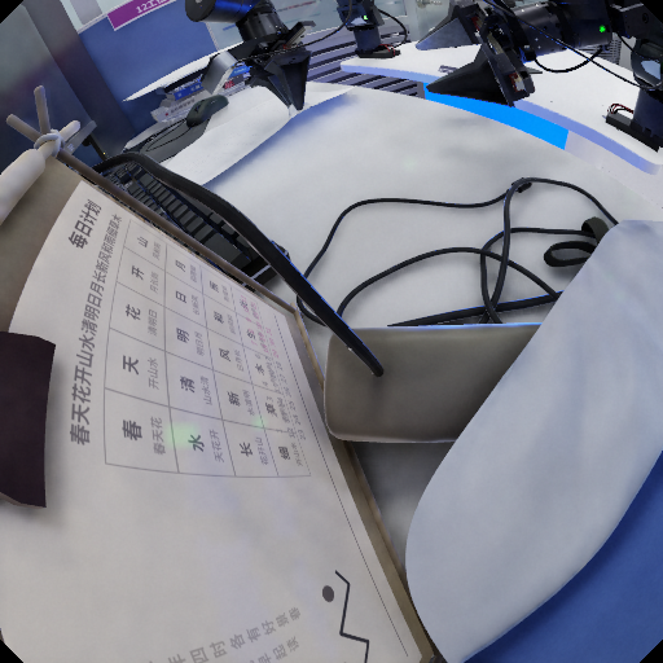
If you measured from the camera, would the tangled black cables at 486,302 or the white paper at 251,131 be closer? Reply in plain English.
Should be the tangled black cables.
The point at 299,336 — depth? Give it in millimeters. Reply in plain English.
170 mm from the camera.
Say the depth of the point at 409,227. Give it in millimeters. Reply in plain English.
Depth: 210 mm.
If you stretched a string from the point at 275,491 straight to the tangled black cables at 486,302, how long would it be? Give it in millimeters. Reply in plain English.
Close to 134 mm.
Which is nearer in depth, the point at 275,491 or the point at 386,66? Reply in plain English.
I'd say the point at 275,491.
